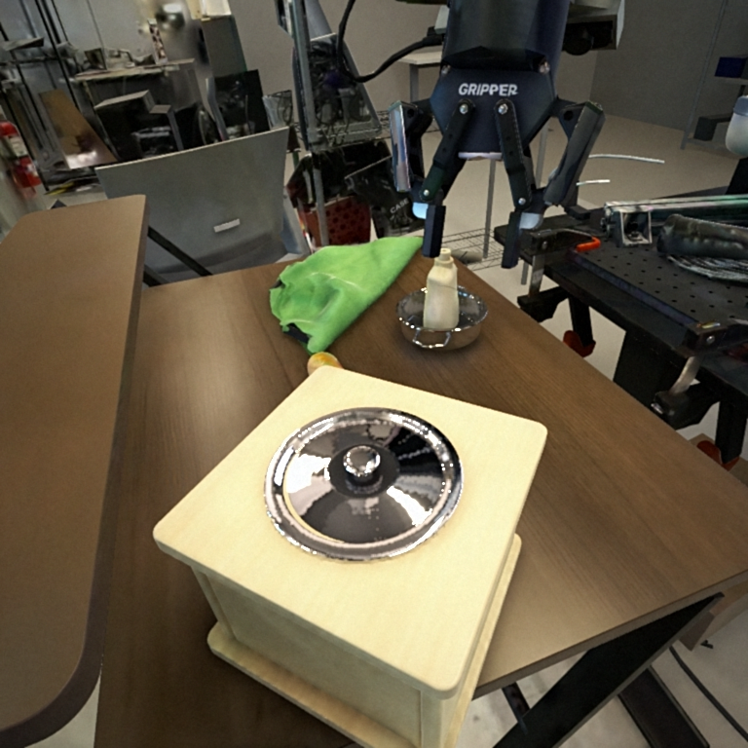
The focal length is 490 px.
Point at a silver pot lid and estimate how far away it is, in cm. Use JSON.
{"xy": [400, 465], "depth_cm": 24.4}
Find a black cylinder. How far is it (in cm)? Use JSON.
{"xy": [707, 239], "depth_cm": 58.7}
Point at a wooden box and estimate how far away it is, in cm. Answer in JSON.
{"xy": [399, 626], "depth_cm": 18.3}
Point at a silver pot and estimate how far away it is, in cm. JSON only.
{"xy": [414, 329], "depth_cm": 52.2}
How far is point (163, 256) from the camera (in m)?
1.16
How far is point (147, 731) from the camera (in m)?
0.26
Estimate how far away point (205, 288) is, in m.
0.69
